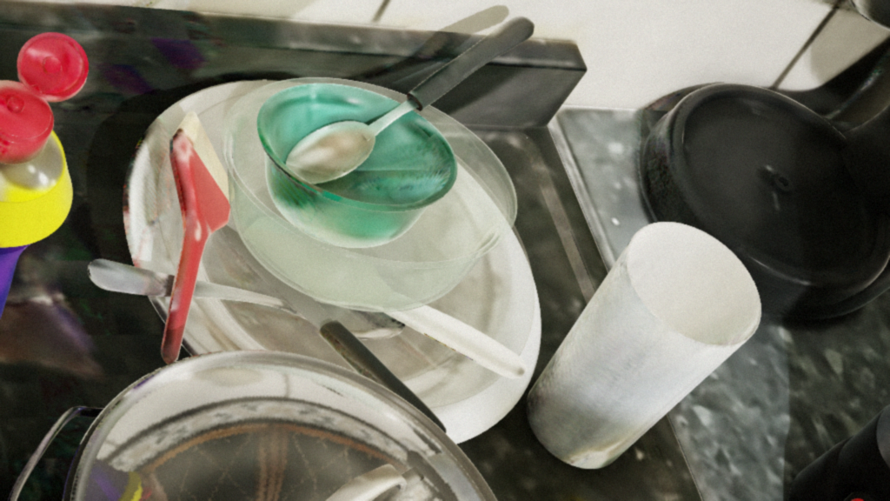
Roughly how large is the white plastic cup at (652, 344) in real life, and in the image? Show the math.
Physical size ≈ 16.2 cm
Endpoints: (572, 465), (721, 243)
Size in pixels = sqrt((721 - 572)^2 + (465 - 243)^2) = 267 px
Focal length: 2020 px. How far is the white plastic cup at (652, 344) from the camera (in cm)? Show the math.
Depth = focal length * physical size / size in pixels = 2020 * 16.2 / 267 = 122.6 cm
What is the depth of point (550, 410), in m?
1.200
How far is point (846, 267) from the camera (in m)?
1.374
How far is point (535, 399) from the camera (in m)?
1.216
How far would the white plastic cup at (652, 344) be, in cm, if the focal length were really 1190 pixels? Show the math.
Depth = focal length * physical size / size in pixels = 1190 * 16.2 / 267 = 72.2 cm
